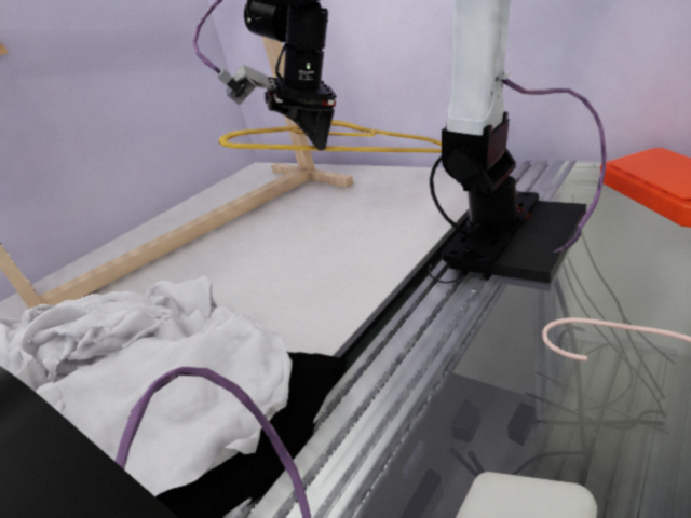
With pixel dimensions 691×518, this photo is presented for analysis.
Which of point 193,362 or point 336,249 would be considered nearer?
point 193,362

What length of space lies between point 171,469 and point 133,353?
13.1cm

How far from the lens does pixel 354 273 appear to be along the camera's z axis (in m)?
0.66

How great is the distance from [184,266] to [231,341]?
1.451ft

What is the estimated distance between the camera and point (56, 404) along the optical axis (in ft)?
1.29

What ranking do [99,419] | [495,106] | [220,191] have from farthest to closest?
[220,191], [495,106], [99,419]

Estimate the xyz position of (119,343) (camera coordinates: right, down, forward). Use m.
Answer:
(-0.224, 0.084, 0.450)

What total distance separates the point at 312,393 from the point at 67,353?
24.5 cm

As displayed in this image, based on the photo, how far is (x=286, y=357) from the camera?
0.42 m

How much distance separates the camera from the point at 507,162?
61.6cm

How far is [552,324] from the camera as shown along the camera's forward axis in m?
0.46

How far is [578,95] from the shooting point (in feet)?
1.97

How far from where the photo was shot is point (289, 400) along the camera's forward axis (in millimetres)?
440

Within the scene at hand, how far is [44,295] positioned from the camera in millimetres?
770

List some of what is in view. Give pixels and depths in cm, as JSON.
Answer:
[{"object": "yellow hanger", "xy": [222, 141], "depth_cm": 73.0}, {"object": "wooden clothes rack", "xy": [227, 210], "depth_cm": 92.9}]

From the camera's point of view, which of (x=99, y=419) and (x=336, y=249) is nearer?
(x=99, y=419)

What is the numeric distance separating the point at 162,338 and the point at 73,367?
3.62 inches

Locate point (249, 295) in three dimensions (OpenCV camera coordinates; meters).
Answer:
(-0.142, 0.054, 0.677)
